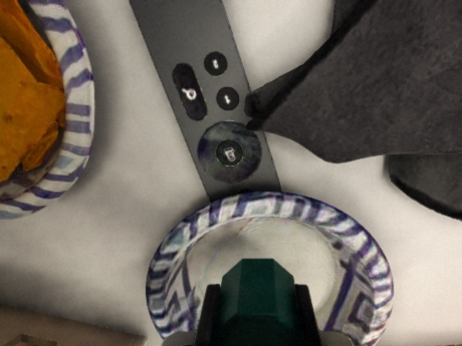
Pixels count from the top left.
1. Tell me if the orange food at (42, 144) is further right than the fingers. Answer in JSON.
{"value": false}
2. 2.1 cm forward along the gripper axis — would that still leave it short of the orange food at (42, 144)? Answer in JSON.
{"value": true}
